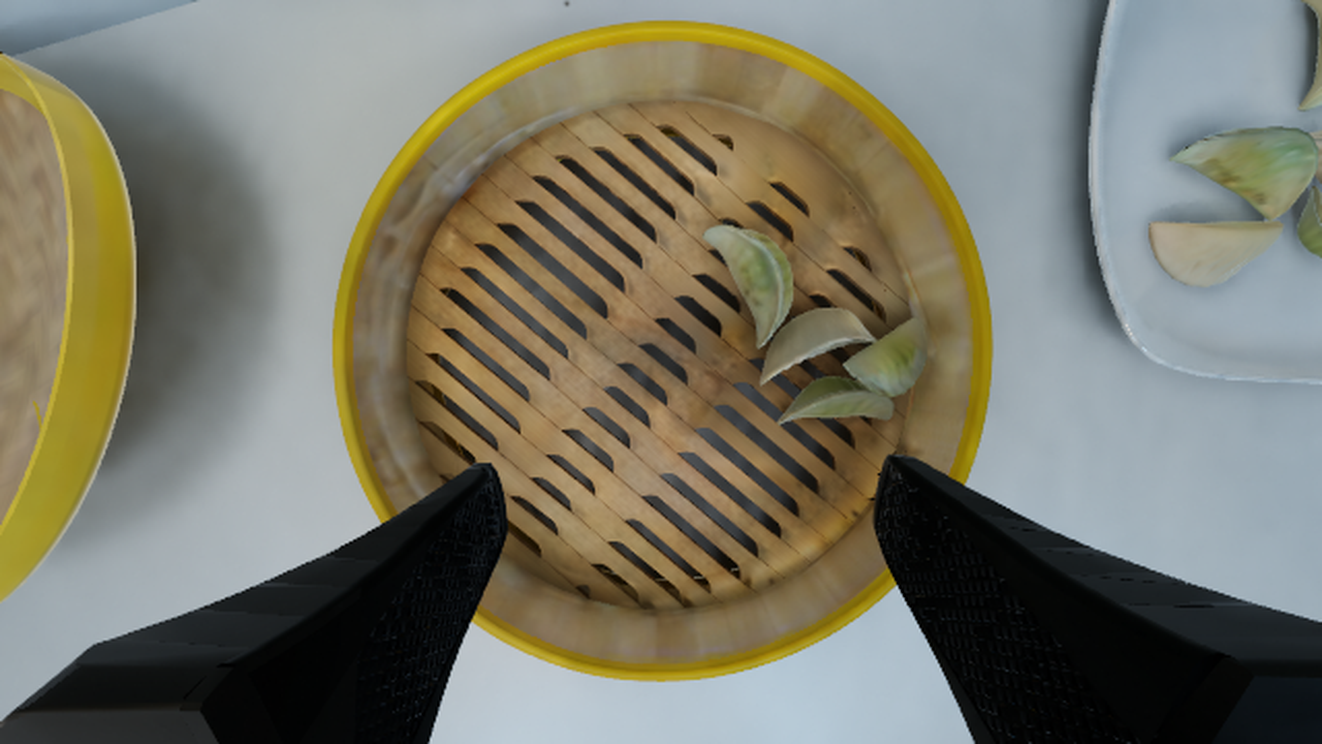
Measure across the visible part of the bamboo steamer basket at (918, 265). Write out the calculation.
Real size ≈ 26.2 cm
Opposite edges: (442, 104), (890, 593)
Size in the image = √((890 - 442)² + (593 - 104)²) = 663 px
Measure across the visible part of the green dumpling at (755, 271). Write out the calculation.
Real size ≈ 4.6 cm
Opposite edges: (734, 227), (781, 322)
Size in the image = √((781 - 734)² + (322 - 227)²) = 106 px
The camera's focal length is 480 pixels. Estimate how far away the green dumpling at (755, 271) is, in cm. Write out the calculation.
Depth = focal length · real size / size in the image = 480 · 4.6 / 106 = 20.8 cm
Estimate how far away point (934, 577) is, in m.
0.094
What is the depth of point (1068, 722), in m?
0.064
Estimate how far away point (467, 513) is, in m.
0.100
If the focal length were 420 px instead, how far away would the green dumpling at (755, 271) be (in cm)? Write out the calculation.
Depth = focal length · real size / size in the image = 420 · 4.6 / 106 = 18.2 cm
